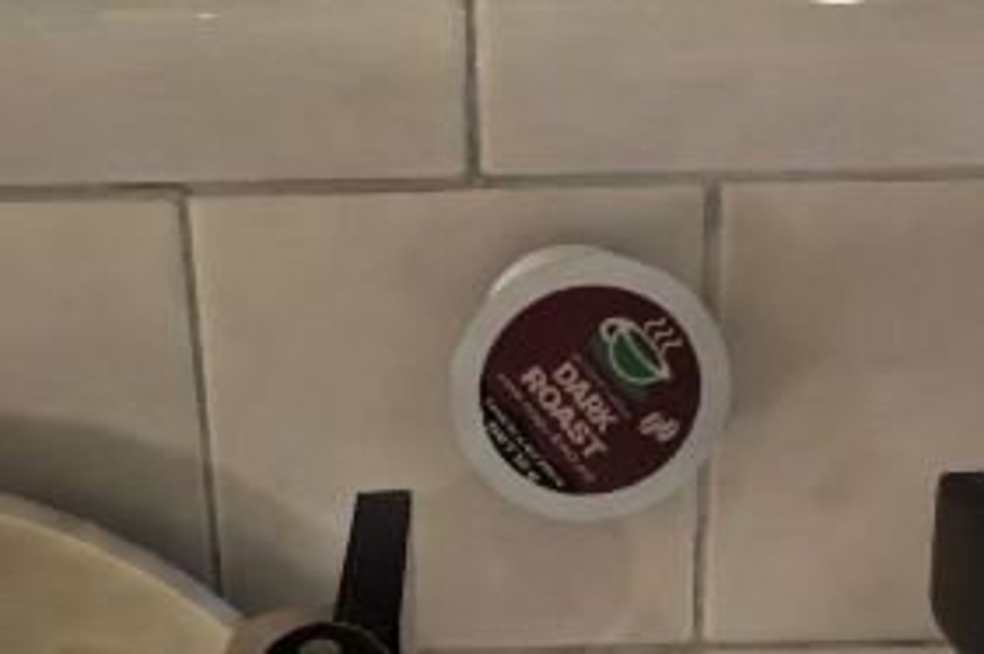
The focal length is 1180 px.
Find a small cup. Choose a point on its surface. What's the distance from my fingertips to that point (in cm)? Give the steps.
Where the fingertips would meet: at (661, 522), depth ~ 16.6 cm
Small cup: at (583, 344), depth ~ 21.0 cm
Forward = object depth - fingertip depth = 21.0 - 16.6 = 4.4 cm
Right of the fingertips ~ -0.6 cm
Down from the fingertips ~ -2.5 cm
Total distance = sqrt(forward**2 + right**2 + down**2) = sqrt(4.4**2 + (-0.6)**2 + (-2.5)**2) = 5.1 cm
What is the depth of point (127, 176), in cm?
24.8
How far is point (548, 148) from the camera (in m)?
0.24
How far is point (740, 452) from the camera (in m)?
0.27
